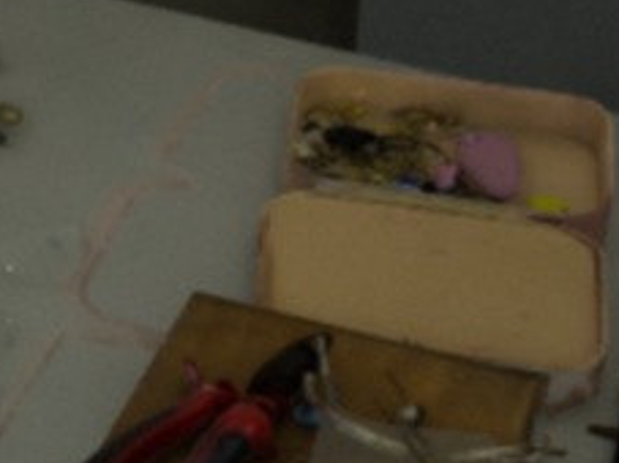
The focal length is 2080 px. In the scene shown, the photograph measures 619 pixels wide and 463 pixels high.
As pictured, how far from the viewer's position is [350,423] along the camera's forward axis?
0.843 meters

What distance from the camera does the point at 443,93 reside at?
3.649ft

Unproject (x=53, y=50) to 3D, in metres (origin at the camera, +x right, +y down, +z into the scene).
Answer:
(-0.144, -0.102, 1.158)

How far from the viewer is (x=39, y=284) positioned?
0.988 metres

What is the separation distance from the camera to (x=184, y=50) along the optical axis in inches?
46.00

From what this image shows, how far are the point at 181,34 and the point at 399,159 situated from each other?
17.5 cm

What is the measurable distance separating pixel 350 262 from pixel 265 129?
0.152 metres

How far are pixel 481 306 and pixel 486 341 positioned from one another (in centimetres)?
2.3

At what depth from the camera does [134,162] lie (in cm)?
107.6

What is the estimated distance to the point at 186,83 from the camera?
1.141m

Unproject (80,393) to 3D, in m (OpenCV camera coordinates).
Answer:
(-0.103, 0.073, 0.927)

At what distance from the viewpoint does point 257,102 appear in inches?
44.54

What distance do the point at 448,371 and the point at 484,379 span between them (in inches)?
0.61

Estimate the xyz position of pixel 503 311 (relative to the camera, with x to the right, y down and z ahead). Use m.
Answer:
(0.089, 0.037, 0.965)

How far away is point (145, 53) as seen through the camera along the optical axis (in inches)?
45.79

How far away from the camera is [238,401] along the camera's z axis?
0.841 metres
